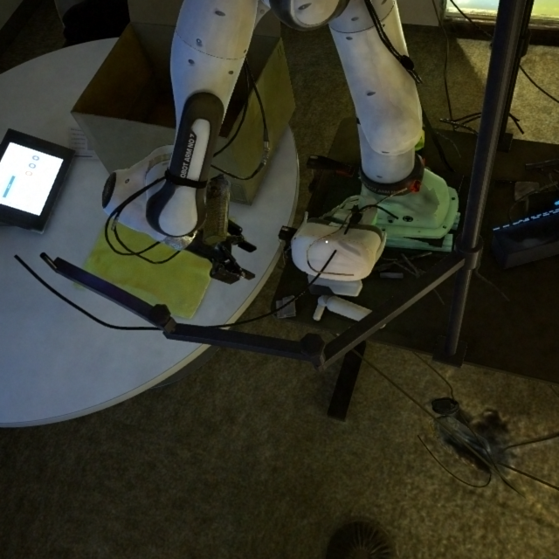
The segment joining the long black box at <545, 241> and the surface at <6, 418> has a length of 1.29 metres.
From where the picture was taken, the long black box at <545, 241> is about 1.24 metres away.
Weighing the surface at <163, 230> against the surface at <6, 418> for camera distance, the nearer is the surface at <163, 230>.
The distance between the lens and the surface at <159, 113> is 1.84 metres.
